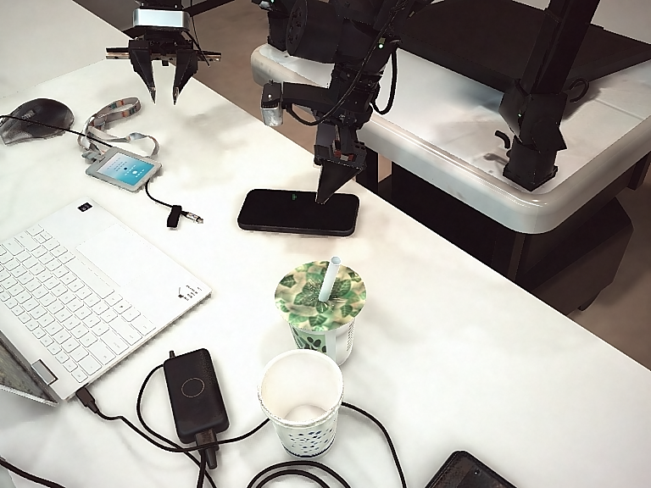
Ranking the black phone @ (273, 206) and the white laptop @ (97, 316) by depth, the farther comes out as the black phone.
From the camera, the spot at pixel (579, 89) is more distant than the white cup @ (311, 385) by 448 millimetres.
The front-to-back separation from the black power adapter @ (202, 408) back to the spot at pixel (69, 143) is 410 millimetres.
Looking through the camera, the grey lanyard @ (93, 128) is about 1020 millimetres away.
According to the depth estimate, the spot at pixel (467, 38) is 1151 millimetres from the camera.
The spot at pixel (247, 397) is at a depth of 642 millimetres.
